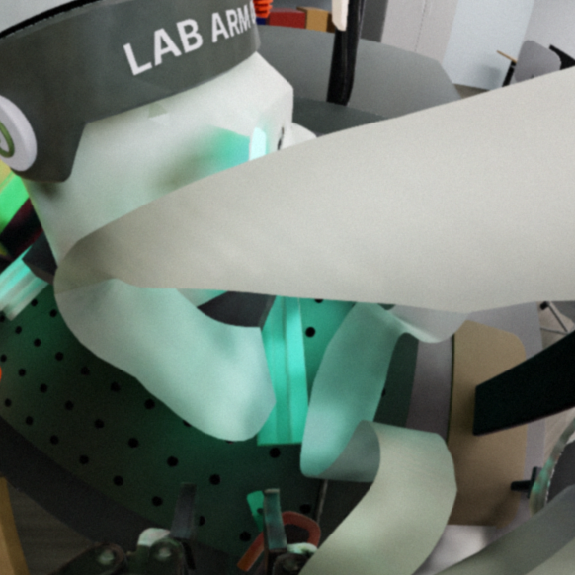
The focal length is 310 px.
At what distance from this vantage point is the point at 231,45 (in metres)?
0.080

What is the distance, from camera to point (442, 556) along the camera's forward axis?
129mm

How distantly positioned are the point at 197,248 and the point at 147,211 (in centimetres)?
1.2

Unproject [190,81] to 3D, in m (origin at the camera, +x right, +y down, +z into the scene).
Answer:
(-0.027, -0.061, 0.075)

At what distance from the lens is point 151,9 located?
5.1 centimetres

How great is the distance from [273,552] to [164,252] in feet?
0.336

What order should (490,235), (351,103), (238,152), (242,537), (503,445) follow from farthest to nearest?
(351,103), (503,445), (242,537), (238,152), (490,235)

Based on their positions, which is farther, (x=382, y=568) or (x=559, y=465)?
(x=559, y=465)

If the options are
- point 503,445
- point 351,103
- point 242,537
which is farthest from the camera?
point 351,103

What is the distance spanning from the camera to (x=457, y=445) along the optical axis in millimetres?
171

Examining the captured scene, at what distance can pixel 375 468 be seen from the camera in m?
0.128

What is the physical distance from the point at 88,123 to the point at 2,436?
226mm

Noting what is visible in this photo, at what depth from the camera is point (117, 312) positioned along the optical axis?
3.26 inches

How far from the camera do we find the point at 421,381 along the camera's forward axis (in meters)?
0.197

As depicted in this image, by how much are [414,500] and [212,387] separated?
7.1cm

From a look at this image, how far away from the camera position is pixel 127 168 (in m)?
0.087

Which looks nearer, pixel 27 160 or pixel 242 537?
pixel 27 160

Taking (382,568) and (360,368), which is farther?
(360,368)

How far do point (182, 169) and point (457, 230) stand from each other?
9.3 centimetres

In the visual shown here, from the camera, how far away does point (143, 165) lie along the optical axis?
89mm

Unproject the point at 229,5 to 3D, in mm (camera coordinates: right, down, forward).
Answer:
(-15, -87, 67)

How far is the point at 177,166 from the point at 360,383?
0.125m

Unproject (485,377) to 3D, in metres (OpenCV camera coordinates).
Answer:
(0.152, 0.068, 0.198)
